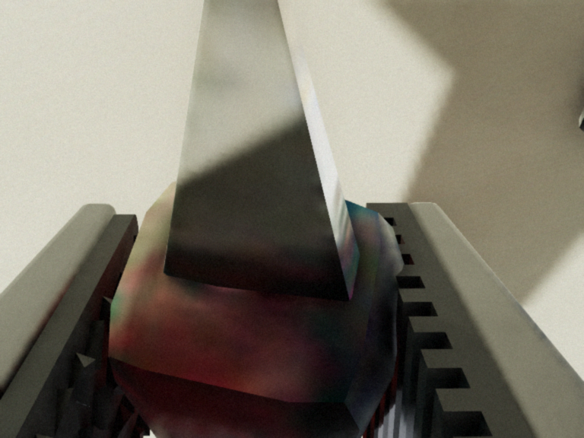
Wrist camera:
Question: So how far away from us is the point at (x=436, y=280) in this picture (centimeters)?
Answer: 5.0 cm

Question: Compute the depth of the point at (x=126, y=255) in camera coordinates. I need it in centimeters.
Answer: 6.0 cm

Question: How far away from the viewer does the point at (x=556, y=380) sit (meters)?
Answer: 0.038 m

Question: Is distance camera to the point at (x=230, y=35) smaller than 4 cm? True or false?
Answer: true

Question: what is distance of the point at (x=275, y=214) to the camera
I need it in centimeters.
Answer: 3.7 cm

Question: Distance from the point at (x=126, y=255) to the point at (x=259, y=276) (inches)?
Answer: 0.8 in

